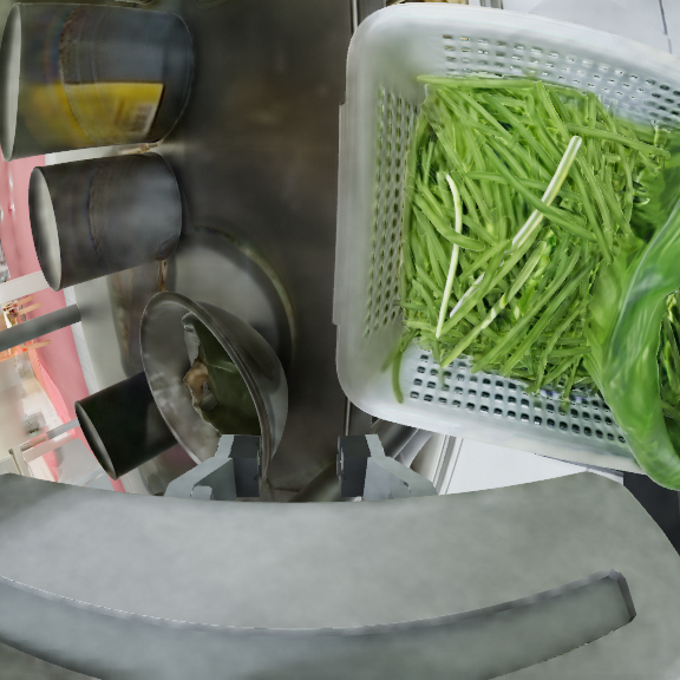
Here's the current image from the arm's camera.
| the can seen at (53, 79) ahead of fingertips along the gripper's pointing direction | 11.0 cm |
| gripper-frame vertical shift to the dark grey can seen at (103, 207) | 10.2 cm up |
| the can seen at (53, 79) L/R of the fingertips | Left |
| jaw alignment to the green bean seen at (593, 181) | 15.7 cm right, then 11.8 cm up |
